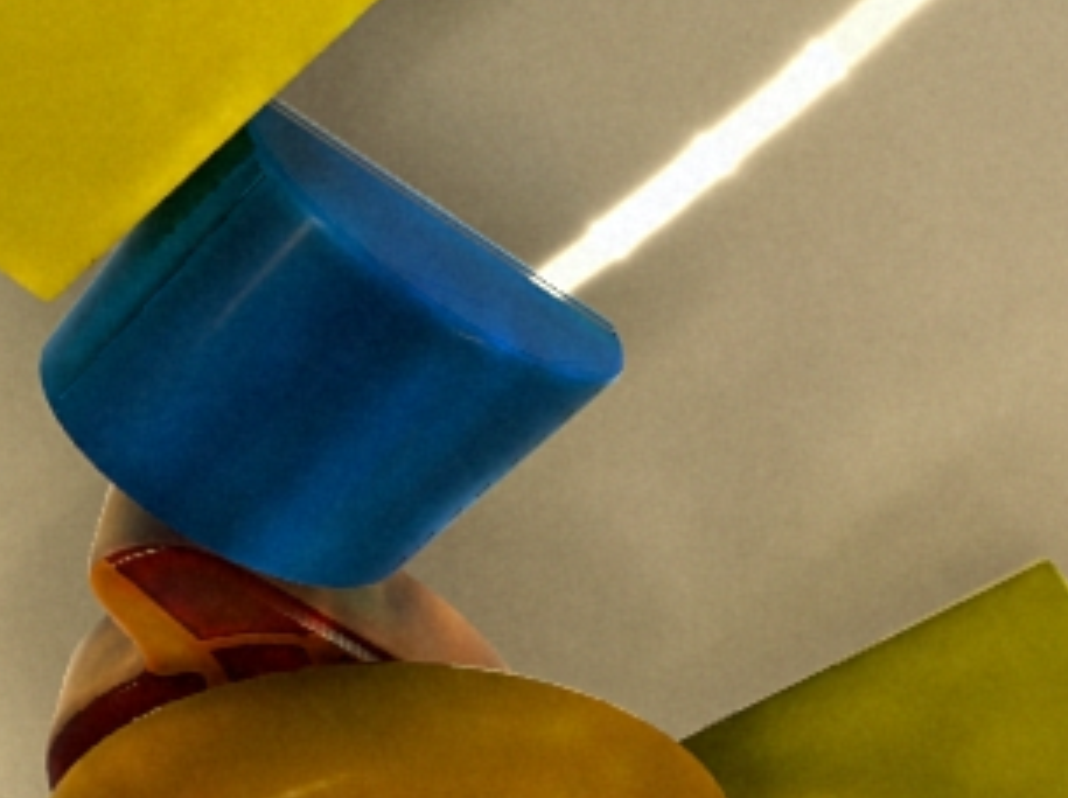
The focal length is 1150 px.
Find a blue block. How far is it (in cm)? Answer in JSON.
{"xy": [323, 313], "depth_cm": 7.8}
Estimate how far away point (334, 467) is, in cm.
8.5
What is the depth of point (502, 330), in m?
0.081
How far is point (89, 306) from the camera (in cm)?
8.7
